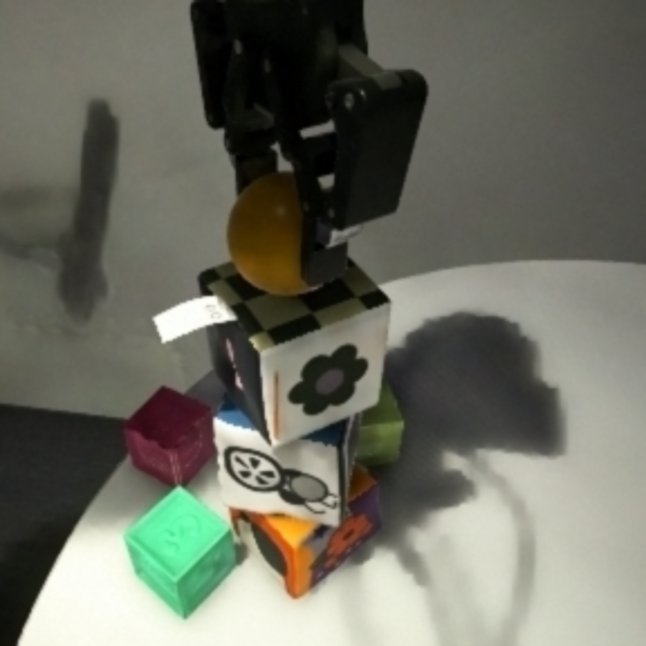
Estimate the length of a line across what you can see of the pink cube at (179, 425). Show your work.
True size ≈ 7.9 cm
Edge pixels: (142, 470), (200, 401)
Size in pixels = √((200 - 142)² + (470 - 401)²) = 90 px
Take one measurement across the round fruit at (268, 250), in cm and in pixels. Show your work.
True size ≈ 5.5 cm
Edge pixels: (255, 179), (276, 293)
Size in pixels = √((276 - 255)² + (293 - 179)²) = 116 px
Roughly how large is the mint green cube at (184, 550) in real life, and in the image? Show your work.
True size ≈ 7.5 cm
Edge pixels: (147, 513), (218, 585)
Size in pixels = √((218 - 147)² + (585 - 513)²) = 101 px
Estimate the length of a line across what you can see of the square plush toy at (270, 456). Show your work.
True size ≈ 8.6 cm
Edge pixels: (215, 448), (352, 470)
Size in pixels = √((352 - 215)² + (470 - 448)²) = 139 px
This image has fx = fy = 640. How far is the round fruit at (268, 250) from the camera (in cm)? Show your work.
Distance from the camera = focal length · true size / size in pixels = 640 · 5.5 / 116 = 30.3 cm
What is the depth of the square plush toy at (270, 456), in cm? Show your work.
Distance from the camera = focal length · true size / size in pixels = 640 · 8.6 / 139 = 39.6 cm
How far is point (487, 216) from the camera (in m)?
1.033
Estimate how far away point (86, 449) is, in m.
1.516
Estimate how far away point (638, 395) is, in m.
0.584
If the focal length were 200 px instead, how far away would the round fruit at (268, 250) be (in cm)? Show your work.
Distance from the camera = focal length · true size / size in pixels = 200 · 5.5 / 116 = 9.5 cm
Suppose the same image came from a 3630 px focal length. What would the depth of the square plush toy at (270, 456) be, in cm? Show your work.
Distance from the camera = focal length · true size / size in pixels = 3630 · 8.6 / 139 = 224.6 cm
